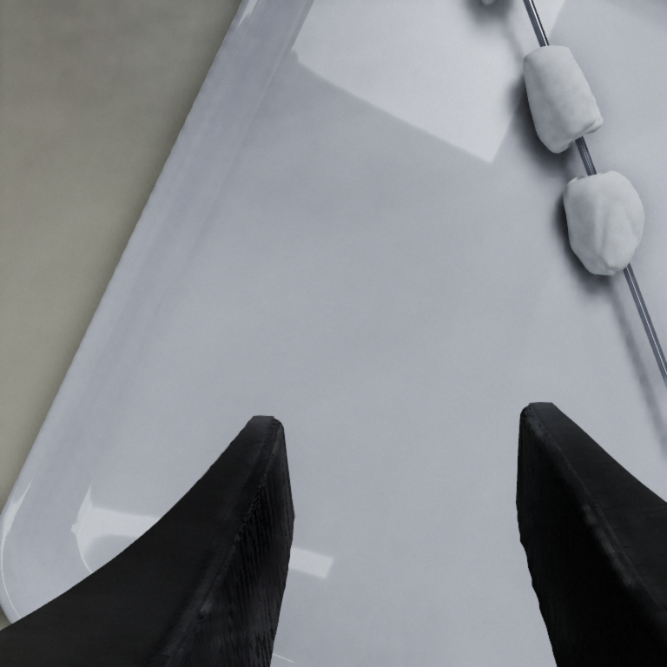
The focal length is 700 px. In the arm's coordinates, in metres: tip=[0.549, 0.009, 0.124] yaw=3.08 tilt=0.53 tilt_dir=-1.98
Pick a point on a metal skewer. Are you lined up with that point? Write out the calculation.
Metal skewer: pixel (662, 361)
Spot straight below the gripper: (339, 417)
Error right in the image ≈ 0.094 m
Error up in the image ≈ 0.013 m
Image right, in the arm's axes = (cos(yaw), sin(yaw)) = (cos(3.08), sin(3.08)) = (-0.998, 0.062)
Image up, in the arm's axes = (-sin(yaw), cos(yaw)) = (-0.062, -0.998)
Move = error right × image right + error up × image up = 0.094 × (-0.998, 0.062) + 0.013 × (-0.062, -0.998) = (-0.095, -0.007) m
Target = tip + move = (0.549, 0.009) + (-0.095, -0.007) = (0.454, 0.002) m
Distance to move = √((-0.095)² + (-0.007)²) = 0.095 m
Lined up (within 0.02 m)? 0.095 ≥ 0.02, so no
